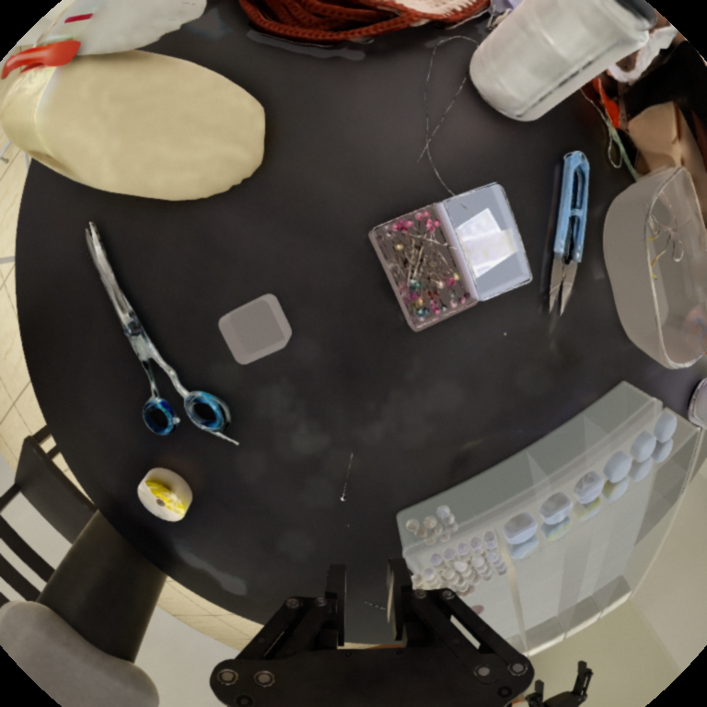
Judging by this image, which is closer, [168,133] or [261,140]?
[168,133]

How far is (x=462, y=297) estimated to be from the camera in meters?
0.16

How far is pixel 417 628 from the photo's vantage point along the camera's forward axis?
0.08 m

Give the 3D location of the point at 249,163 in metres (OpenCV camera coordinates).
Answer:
(-0.051, -0.094, 0.132)

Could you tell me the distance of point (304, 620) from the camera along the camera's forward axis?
0.261 feet

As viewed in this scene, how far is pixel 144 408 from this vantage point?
0.17 metres

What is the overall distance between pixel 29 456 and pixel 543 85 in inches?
50.85

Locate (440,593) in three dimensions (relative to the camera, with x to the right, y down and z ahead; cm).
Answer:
(3.2, 8.7, 8.9)

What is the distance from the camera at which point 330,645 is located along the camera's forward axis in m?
0.07

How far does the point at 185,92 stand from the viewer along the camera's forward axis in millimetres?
92

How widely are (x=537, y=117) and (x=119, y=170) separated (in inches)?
8.52

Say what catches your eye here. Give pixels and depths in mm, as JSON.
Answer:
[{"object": "blue thread snips", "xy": [575, 255], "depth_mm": 149}, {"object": "scissors", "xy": [133, 336], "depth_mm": 156}, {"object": "large clear compartment case", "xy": [504, 480], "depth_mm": 185}]

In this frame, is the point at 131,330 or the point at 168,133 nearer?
the point at 168,133

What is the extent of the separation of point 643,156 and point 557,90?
0.351 feet

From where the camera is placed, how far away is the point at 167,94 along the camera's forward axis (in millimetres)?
89

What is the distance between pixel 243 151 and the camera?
12.5cm

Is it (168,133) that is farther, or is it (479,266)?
(479,266)

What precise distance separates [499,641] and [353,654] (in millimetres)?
45
